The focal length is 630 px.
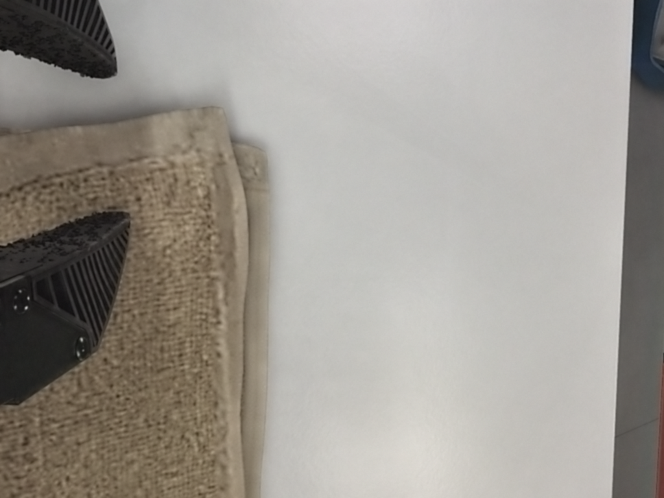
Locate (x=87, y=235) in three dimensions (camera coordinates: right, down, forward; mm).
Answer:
(-67, -4, 174)

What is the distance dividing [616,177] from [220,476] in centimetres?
28.4

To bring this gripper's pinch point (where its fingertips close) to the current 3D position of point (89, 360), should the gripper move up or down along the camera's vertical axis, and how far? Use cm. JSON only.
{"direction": "down", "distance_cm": 7.2}

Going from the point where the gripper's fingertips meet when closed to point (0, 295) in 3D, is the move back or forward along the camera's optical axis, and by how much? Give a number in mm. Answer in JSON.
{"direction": "back", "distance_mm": 75}

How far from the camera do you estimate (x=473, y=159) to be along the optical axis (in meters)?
0.319

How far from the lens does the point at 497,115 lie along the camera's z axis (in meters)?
0.324

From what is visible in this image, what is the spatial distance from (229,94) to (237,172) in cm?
3.4

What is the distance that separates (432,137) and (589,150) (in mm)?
118

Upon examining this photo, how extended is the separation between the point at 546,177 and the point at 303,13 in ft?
0.551

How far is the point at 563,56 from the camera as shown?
1.128ft

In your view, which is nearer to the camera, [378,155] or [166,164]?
[166,164]

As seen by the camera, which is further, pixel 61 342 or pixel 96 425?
pixel 96 425

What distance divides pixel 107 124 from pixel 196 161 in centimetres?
3.3

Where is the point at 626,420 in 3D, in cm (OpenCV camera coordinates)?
(86.9, 50.7, 187.6)

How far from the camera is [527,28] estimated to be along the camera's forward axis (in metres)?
0.327

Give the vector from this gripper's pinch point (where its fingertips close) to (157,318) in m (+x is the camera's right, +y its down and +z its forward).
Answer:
(0.005, 0.058, 0.037)

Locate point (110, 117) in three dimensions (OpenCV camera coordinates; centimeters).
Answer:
(-7.9, -4.7, 22.5)

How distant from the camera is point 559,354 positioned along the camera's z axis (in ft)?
1.235

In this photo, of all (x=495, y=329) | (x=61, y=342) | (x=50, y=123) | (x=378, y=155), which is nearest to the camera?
(x=61, y=342)

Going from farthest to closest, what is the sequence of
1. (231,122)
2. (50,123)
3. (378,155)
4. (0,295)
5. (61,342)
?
(378,155)
(231,122)
(50,123)
(61,342)
(0,295)

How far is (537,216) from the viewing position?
1.148ft

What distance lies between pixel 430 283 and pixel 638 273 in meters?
1.712

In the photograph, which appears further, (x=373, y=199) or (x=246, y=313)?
(x=373, y=199)

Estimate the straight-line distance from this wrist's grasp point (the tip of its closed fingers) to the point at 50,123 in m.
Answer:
0.033

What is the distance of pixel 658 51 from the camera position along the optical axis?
5.357 feet

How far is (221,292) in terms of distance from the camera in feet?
0.803

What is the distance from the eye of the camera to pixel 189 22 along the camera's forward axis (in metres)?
0.235
